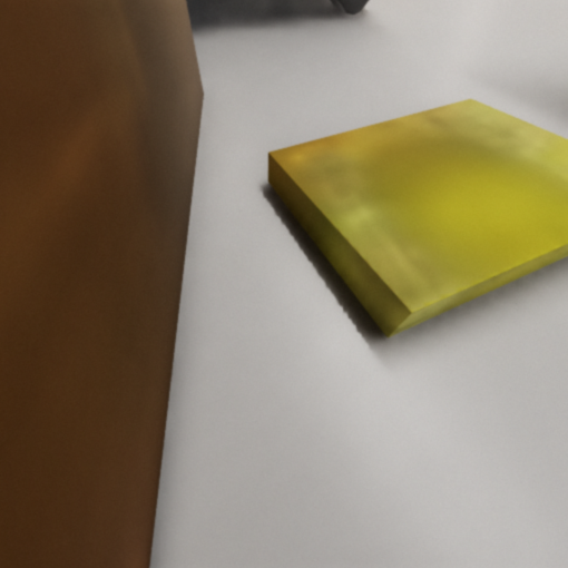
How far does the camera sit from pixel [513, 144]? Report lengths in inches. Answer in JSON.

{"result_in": 4.0}

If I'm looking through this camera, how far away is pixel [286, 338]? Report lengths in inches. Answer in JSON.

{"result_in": 2.9}

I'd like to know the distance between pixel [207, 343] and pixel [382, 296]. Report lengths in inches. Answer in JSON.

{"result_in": 1.7}

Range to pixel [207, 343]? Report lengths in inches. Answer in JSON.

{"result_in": 2.9}

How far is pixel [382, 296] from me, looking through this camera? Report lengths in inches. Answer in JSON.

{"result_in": 2.7}

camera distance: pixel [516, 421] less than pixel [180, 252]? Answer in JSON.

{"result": true}

